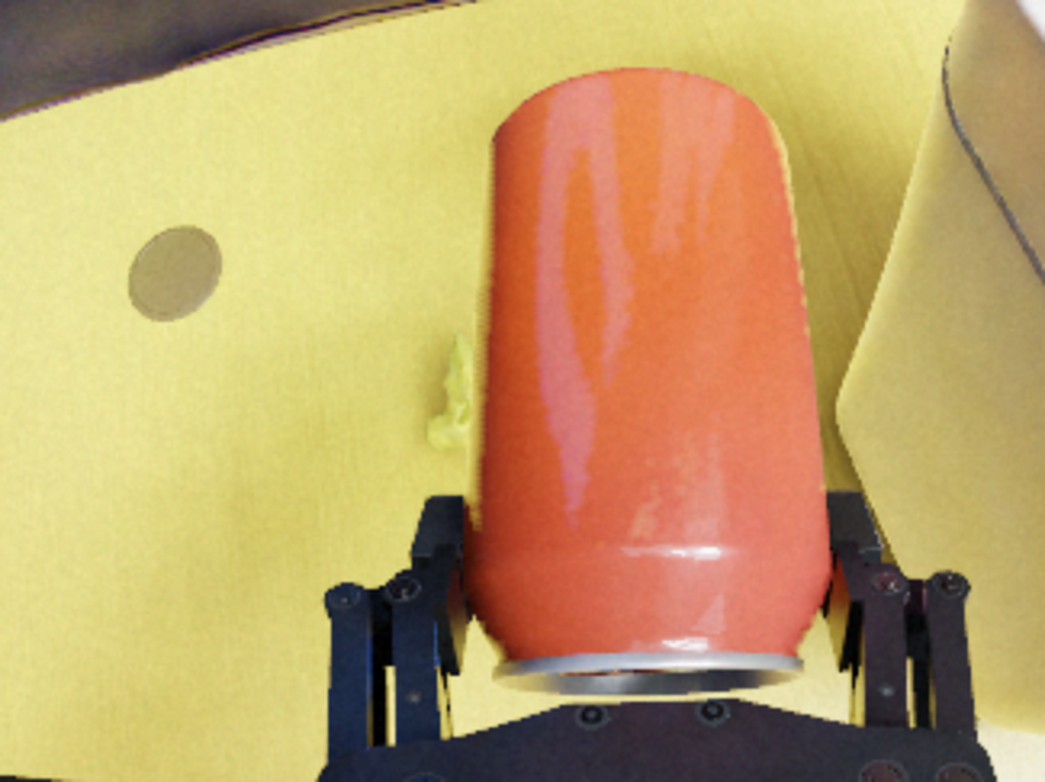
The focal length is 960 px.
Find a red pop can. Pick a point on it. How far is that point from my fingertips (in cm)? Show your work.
Where the fingertips would meet: at (645, 518), depth ~ 17.9 cm
Red pop can: at (680, 407), depth ~ 14.8 cm
Ahead = object depth - fingertip depth = 14.8 - 17.9 = -3.1 cm
Right of the fingertips ~ 0.4 cm
Down from the fingertips ~ -2.4 cm
Distance = sqrt(ahead**2 + right**2 + down**2) = sqrt((-3.1)**2 + 0.4**2 + (-2.4)**2) = 3.9 cm
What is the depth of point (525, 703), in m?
0.397
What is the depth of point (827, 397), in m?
0.452
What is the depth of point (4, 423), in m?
0.457
